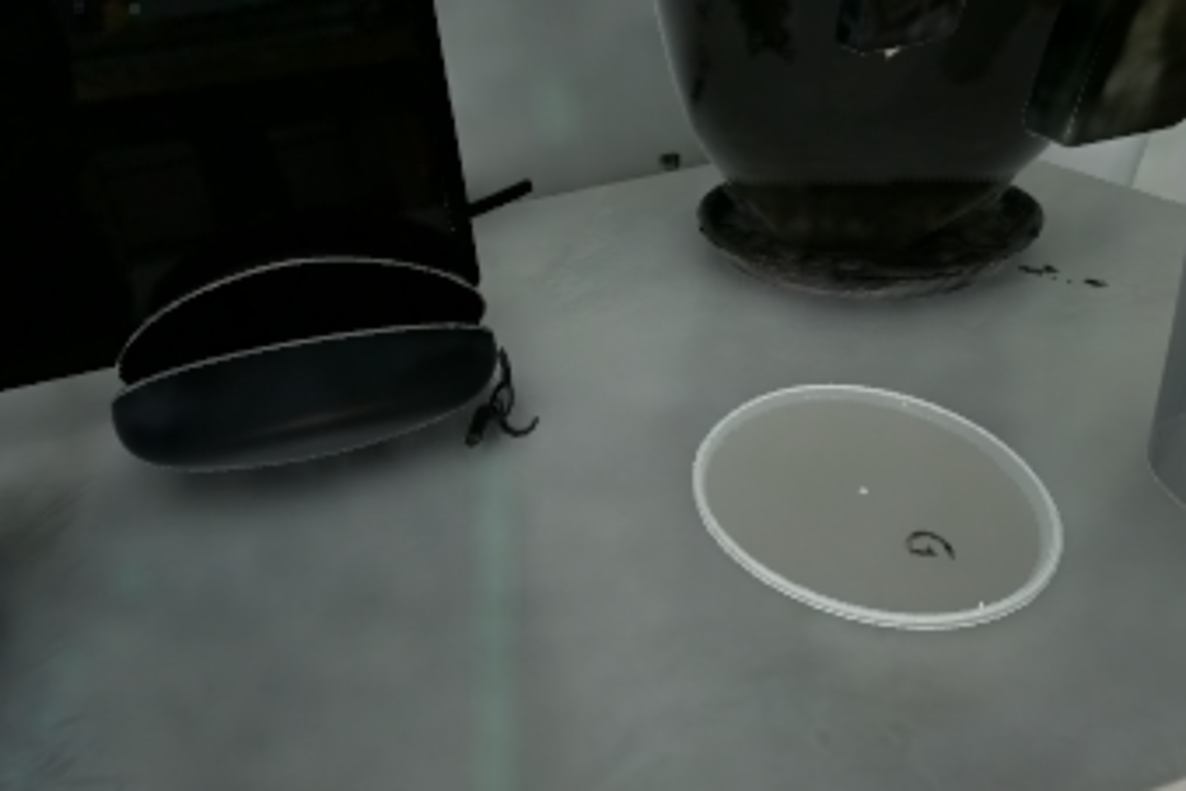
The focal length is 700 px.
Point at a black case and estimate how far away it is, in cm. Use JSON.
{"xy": [386, 344], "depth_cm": 26.5}
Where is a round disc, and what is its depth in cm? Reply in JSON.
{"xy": [977, 533], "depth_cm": 22.5}
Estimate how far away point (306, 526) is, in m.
0.264
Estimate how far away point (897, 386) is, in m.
0.293
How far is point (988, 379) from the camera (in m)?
0.290
